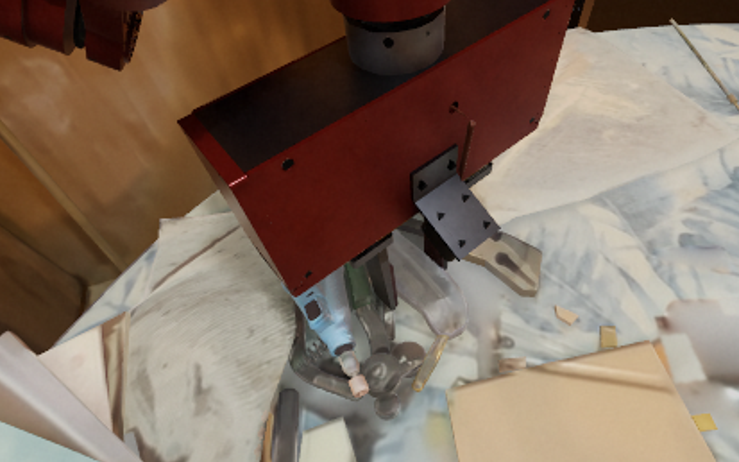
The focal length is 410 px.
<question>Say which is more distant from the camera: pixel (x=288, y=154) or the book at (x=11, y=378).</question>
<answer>book at (x=11, y=378)</answer>
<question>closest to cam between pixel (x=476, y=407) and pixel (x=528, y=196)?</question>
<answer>pixel (x=476, y=407)</answer>
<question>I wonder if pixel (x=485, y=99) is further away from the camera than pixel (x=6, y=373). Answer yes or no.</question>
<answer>No.</answer>
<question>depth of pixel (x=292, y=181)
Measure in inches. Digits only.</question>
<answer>5.5</answer>
